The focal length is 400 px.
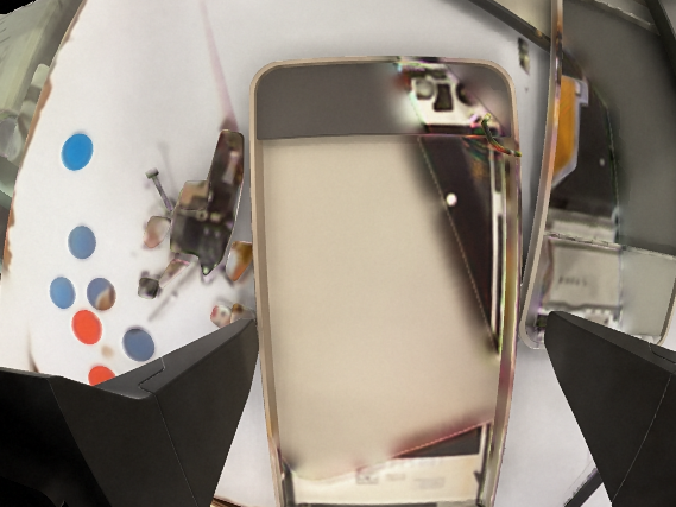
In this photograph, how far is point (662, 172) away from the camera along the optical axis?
0.111m

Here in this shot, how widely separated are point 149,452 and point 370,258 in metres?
0.079

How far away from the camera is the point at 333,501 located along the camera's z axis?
124 mm

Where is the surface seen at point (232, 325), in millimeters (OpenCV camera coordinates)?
(-28, 19, 103)

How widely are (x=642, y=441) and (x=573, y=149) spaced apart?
0.087m

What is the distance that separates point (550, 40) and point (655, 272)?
0.088m

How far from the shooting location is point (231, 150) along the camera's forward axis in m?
0.113

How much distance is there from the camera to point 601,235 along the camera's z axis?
11.5 cm

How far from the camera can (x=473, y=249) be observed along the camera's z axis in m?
0.114

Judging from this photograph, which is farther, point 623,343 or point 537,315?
point 537,315

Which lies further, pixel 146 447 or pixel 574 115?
pixel 574 115

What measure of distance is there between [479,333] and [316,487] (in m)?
0.077

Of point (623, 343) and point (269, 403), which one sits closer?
point (623, 343)

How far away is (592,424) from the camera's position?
7.9 centimetres

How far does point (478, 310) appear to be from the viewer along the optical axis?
11.6cm

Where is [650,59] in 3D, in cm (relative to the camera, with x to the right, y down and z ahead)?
(11.3, -7.2, 10.4)

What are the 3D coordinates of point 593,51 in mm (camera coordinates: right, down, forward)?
(85, -69, 105)

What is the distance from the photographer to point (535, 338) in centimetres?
11.7

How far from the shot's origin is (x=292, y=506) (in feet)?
0.411

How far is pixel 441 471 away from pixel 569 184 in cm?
10.4

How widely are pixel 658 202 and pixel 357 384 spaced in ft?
0.408
